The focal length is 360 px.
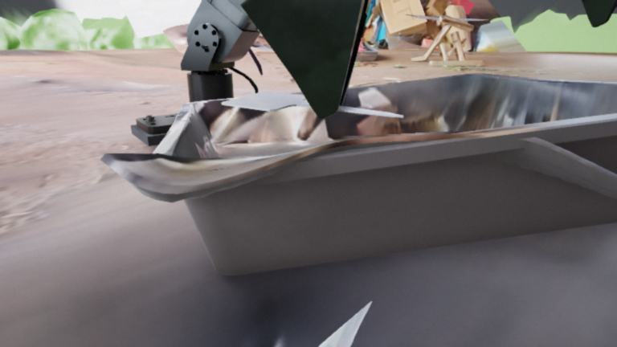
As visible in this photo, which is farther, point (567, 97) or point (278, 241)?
point (567, 97)

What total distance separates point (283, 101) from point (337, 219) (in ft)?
0.264

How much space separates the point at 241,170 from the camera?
0.148 meters

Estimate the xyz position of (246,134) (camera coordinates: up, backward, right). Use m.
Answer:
(0.046, -0.420, -0.073)

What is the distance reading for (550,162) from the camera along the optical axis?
183mm

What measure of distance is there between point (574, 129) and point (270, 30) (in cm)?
16.2

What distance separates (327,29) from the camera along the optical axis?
0.180m

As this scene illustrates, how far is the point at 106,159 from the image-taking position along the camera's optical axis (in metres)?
0.137

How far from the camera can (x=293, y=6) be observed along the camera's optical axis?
174 millimetres

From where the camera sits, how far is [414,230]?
20.9 centimetres

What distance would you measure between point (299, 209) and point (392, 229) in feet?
0.192

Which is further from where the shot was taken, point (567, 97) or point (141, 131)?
point (141, 131)

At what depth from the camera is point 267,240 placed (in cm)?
19.0

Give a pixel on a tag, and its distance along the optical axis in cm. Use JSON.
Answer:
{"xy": [267, 98], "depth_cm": 22.7}

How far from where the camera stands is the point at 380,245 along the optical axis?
8.26 inches

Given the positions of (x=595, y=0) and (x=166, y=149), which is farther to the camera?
(x=595, y=0)

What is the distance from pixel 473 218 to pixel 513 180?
3.1cm

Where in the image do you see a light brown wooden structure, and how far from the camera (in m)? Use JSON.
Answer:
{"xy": [460, 23], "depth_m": 1.838}

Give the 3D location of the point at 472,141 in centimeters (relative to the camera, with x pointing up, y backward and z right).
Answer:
(1.5, -17.2, 7.9)
